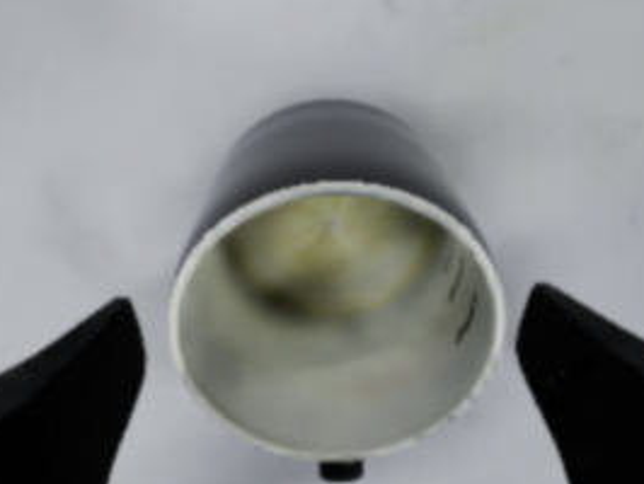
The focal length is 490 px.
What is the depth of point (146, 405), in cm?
24.0
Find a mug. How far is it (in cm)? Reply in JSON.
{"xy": [308, 277], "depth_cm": 19.7}
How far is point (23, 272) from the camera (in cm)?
20.5
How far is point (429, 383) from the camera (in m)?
0.14
